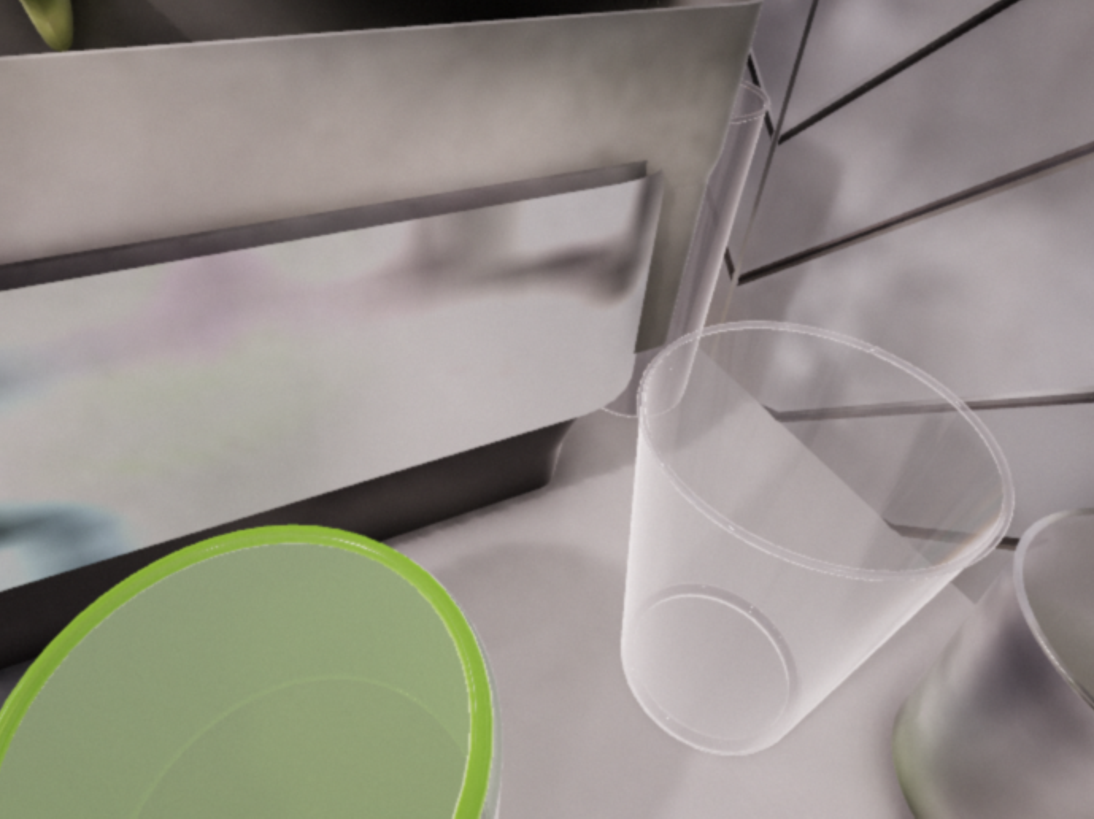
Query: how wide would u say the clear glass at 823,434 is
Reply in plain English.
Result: About 99 millimeters.
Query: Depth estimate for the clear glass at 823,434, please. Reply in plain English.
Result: The clear glass at 823,434 sits about 185 millimeters away.
